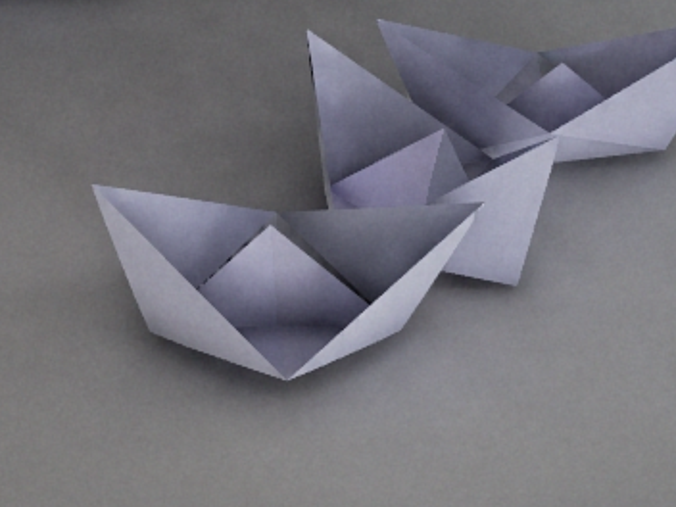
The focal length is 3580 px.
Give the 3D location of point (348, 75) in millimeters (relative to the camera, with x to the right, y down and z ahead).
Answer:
(5, -76, 1538)

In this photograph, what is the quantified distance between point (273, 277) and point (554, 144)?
126 mm

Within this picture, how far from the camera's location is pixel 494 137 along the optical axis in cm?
155.1

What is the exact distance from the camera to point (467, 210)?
143.7 centimetres

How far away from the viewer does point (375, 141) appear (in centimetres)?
155.0

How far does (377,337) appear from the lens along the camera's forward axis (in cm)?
145.7

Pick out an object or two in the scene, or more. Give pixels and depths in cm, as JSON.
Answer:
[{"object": "paper boat", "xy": [450, 81], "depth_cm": 154.3}]

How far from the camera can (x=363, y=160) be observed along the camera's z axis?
5.094ft

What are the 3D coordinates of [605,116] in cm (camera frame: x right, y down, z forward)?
(11.6, -5.9, 154.7)

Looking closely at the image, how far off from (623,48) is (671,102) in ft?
0.130

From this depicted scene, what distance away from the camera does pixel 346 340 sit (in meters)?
1.432

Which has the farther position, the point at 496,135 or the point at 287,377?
the point at 496,135

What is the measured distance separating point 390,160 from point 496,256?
0.068 metres

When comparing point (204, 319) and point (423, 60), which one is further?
point (423, 60)

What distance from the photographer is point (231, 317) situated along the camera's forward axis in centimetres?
146.5

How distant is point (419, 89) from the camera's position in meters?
1.557

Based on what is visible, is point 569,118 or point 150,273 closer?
point 150,273

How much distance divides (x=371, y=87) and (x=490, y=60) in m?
0.078
